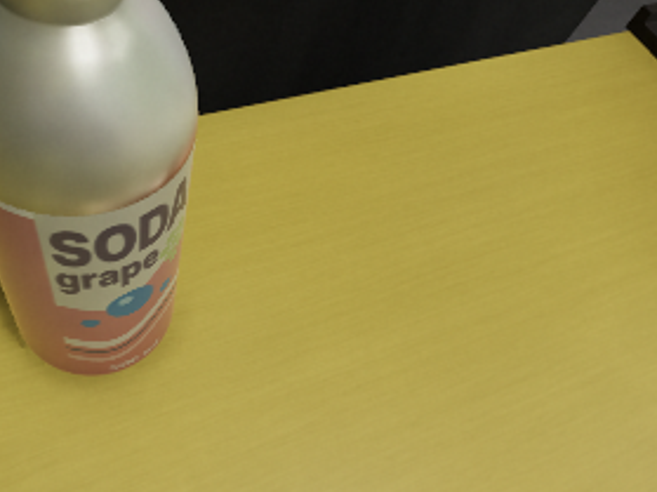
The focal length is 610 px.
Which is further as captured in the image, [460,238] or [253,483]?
[460,238]

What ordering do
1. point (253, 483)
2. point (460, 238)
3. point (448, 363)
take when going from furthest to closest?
point (460, 238), point (448, 363), point (253, 483)

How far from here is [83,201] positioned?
136 mm

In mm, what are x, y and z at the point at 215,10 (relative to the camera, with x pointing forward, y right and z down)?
(809, -155, -320)

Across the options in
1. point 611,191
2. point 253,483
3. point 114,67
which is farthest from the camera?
point 611,191

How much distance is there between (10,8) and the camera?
0.373ft

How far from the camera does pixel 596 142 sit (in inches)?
15.91

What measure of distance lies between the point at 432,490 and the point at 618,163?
0.808 ft

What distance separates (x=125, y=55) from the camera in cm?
12.4

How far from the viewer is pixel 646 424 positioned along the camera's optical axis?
0.999 feet

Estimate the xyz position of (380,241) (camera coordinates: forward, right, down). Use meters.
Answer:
(0.318, 0.025, -0.002)

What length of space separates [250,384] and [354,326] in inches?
2.29

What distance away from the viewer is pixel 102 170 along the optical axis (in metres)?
0.132

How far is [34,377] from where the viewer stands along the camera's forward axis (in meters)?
0.234

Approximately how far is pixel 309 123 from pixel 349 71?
0.812 m

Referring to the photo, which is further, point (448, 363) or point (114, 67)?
point (448, 363)

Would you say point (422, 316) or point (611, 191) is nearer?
point (422, 316)

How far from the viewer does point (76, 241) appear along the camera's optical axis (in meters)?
0.149

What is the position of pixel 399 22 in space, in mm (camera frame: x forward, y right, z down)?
(1067, 117, -385)

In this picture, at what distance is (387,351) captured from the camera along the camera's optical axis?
11.26 inches

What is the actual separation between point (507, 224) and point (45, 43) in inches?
11.00

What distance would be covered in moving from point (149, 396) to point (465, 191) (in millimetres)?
206

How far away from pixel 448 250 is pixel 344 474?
0.131 metres
